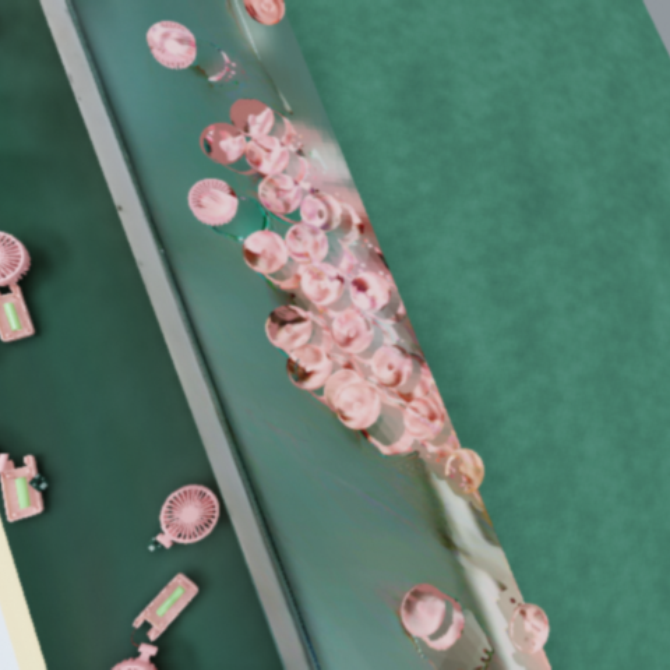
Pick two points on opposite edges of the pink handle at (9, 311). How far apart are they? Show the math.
Actual span ≈ 8.3 cm
Edge pixels: (4, 294), (19, 339)
Span in the image = √((19 − 4)² + (339 − 294)²) = 47 px
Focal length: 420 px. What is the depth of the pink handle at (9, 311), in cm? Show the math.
Distance from the camera = focal length × actual span ÷ span in the image = 420 × 8.3 ÷ 47 = 74.2 cm
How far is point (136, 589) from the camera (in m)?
0.71
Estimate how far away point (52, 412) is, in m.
0.72
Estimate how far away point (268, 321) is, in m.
0.83
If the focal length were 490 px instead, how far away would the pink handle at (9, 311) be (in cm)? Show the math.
Distance from the camera = focal length × actual span ÷ span in the image = 490 × 8.3 ÷ 47 = 86.5 cm
